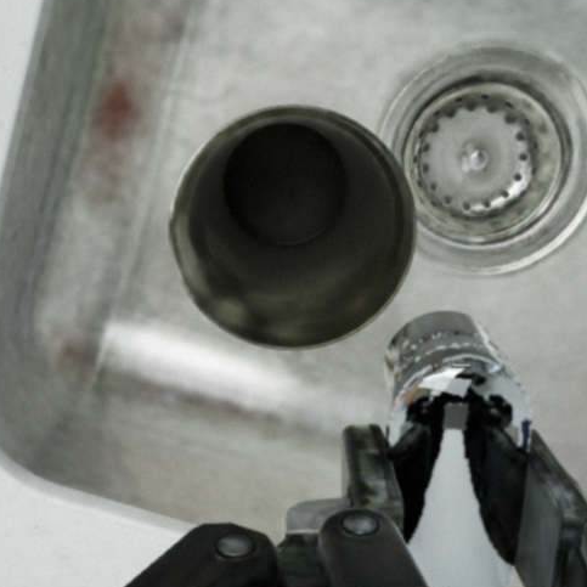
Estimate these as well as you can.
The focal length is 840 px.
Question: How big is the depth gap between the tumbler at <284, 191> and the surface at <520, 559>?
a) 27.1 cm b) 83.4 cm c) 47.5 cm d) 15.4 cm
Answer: a

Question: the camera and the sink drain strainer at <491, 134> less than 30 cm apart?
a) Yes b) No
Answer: b

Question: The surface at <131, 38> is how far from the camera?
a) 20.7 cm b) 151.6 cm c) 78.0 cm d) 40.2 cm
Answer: d

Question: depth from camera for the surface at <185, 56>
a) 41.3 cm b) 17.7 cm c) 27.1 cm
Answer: a

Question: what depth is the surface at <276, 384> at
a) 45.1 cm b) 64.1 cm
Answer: a

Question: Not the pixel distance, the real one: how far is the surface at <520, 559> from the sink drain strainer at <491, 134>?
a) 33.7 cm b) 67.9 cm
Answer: a

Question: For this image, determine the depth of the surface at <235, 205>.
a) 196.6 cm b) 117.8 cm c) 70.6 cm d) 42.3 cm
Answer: d

